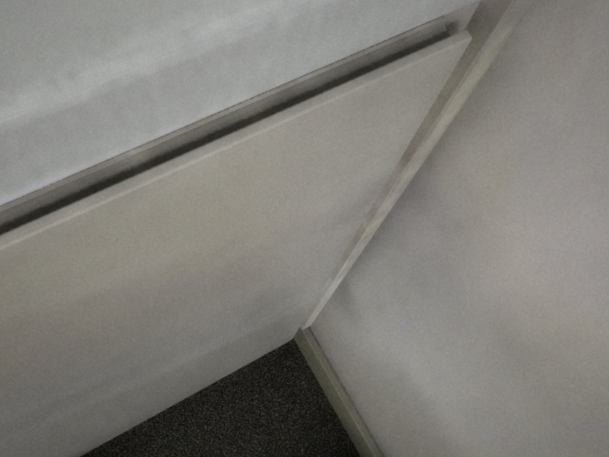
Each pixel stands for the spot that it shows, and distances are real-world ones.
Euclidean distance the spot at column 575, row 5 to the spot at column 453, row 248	20 cm.
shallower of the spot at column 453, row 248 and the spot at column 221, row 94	The spot at column 221, row 94.
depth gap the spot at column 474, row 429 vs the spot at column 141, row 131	35 cm.
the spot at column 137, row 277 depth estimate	26 cm.
